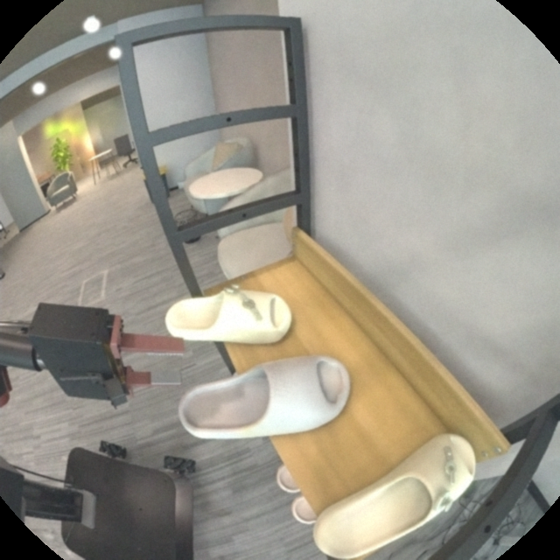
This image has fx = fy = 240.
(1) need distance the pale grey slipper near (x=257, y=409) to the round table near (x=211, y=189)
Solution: 1653 mm
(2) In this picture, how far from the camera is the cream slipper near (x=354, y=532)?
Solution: 172 mm
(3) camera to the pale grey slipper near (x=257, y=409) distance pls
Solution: 320 mm
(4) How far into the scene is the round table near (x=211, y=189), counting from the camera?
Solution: 1655 mm
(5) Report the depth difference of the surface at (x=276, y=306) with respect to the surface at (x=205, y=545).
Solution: -128 mm
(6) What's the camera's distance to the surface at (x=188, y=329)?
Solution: 422 mm
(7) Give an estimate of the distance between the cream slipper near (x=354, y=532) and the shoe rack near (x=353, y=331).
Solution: 339 mm
